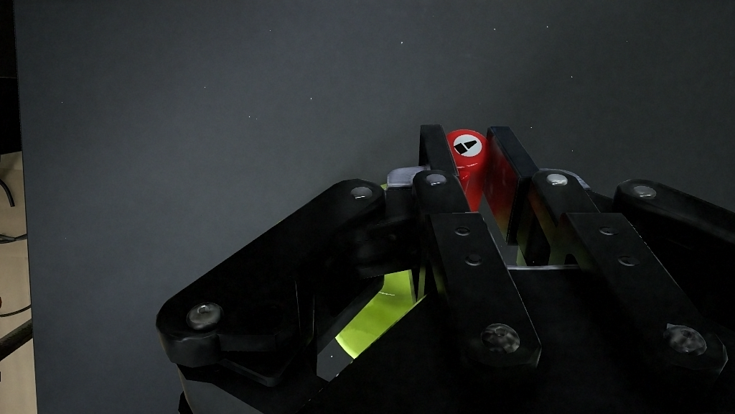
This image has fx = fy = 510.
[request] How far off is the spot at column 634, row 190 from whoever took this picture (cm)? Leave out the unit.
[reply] 11.7
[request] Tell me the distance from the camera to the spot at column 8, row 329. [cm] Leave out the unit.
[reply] 120.3
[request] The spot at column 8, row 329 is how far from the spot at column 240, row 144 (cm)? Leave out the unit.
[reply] 120.5
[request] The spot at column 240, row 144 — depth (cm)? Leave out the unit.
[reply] 33.1
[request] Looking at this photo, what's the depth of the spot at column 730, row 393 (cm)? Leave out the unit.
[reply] 7.0
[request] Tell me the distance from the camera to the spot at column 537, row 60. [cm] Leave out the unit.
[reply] 31.6
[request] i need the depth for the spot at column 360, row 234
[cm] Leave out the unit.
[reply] 11.2
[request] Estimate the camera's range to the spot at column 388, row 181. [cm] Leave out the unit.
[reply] 13.3
